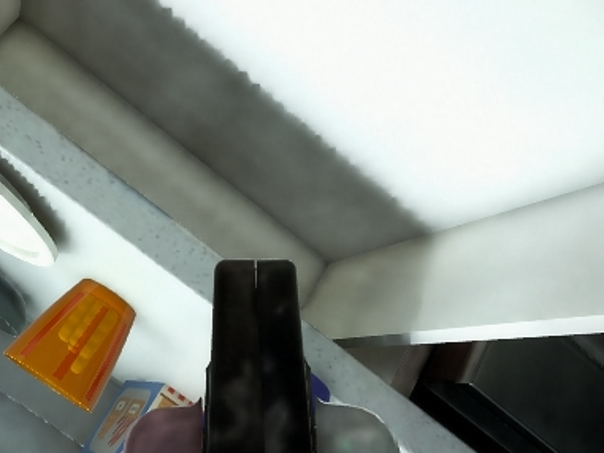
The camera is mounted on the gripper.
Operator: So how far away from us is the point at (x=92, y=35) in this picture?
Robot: 532 millimeters.
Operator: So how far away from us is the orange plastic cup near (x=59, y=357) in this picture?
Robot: 457 millimeters.
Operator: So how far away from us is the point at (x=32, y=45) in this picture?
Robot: 567 millimeters.
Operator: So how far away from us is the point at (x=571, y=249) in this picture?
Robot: 374 millimeters.
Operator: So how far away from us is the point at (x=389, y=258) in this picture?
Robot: 555 millimeters.
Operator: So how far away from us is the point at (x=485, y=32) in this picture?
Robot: 345 millimeters.
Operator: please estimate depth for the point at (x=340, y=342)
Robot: 538 millimeters.
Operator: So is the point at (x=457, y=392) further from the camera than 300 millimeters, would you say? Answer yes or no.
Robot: Yes.
